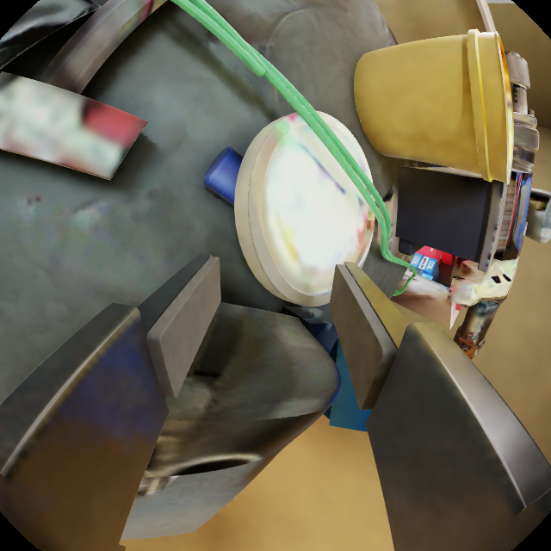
how far away is the green cord at (204, 18) from the camera in this shot

5.4 cm

how far away is the yellow tub at (457, 101) from the camera in this shot

8.4 cm

how far away is the white red block at (81, 140) from the camera in this shot

5.4 cm

how far away is the blue pipe at (219, 172) from the camera in this shot

9.7 cm

